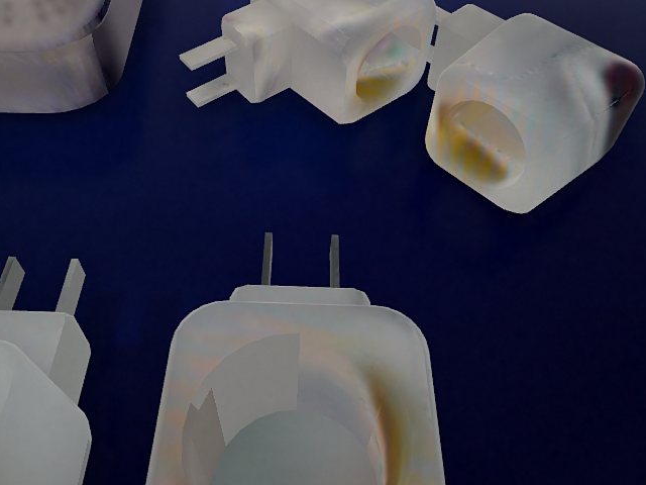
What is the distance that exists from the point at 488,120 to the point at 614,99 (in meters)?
0.037

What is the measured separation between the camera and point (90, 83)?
0.180 meters

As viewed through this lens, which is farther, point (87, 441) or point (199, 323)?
point (87, 441)

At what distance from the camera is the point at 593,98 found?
0.499ft

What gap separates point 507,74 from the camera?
0.513 feet

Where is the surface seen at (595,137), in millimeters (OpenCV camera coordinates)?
(73, -28, 161)

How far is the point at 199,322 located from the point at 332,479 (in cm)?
3.3

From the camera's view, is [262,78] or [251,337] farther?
[262,78]

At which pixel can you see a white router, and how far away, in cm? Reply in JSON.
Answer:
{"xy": [0, 76], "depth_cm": 17.0}

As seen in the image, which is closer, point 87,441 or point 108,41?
point 87,441

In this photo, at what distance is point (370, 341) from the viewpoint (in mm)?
78

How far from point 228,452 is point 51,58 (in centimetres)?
13.1

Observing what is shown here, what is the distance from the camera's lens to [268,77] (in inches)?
7.24

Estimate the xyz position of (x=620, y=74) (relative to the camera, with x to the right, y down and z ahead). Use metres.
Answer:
(0.078, -0.044, 0.158)

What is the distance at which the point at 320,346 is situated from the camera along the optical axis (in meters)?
0.078

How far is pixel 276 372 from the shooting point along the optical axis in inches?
3.30

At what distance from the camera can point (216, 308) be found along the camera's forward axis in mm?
79
